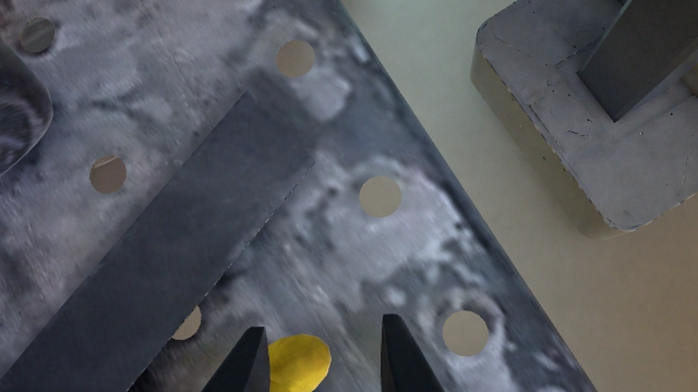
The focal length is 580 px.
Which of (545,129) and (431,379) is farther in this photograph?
(545,129)

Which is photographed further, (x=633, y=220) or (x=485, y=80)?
(x=485, y=80)

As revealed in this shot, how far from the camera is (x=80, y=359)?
0.514ft

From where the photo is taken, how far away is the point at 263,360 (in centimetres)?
10.6

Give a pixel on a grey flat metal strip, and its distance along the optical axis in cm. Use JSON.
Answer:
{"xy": [141, 274], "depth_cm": 16.2}

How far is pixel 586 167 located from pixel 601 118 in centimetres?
10.1

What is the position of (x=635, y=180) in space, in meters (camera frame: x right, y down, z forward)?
(0.532, -0.029, 1.087)

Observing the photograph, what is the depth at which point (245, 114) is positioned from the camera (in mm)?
174

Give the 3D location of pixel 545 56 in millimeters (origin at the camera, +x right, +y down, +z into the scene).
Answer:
(386, -275, 1147)

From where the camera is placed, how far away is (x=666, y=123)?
1096mm

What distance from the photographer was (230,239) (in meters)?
0.164

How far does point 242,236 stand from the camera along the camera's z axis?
0.164 metres

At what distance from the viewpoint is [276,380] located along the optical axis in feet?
0.468

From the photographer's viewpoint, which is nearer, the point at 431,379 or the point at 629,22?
the point at 431,379

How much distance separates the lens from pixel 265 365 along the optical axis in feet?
0.355

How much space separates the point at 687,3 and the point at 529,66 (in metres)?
0.417

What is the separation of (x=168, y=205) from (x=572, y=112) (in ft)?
3.548
